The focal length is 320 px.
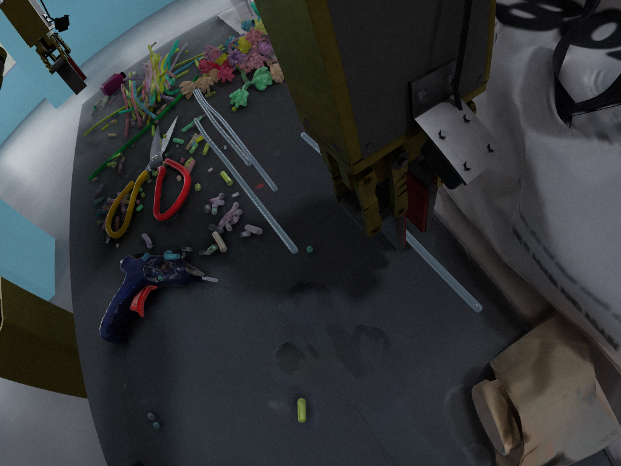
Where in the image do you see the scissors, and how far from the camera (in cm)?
(154,156), 43.1 cm

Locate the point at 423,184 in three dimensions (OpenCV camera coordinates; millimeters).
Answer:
(73, -32, 195)

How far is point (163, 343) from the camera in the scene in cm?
28.5

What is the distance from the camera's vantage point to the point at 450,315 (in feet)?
0.76

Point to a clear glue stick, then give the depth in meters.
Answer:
(475, 306), 0.225 meters

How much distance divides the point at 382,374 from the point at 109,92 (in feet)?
2.92

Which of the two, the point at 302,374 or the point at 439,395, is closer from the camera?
the point at 439,395

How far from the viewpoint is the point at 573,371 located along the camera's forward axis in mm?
131

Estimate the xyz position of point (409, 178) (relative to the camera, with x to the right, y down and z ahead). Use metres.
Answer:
(0.066, -0.036, 0.202)

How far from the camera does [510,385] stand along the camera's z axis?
151mm

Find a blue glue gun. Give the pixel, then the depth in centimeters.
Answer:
(145, 269), 30.2 centimeters

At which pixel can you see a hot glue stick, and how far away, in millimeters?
(273, 224), 313 millimeters

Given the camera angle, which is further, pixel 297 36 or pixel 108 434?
pixel 108 434

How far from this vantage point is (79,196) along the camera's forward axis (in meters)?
0.47

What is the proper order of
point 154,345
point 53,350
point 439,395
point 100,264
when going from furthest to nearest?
point 53,350 → point 100,264 → point 154,345 → point 439,395

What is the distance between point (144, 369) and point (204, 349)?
77 mm

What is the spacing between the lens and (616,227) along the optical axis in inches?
4.63

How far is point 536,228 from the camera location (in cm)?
15.1

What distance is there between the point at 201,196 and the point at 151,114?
246 millimetres

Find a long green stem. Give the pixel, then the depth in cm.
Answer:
(133, 140), 49.8 cm

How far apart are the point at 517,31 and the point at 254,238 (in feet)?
0.97

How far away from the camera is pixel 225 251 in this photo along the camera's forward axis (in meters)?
0.32
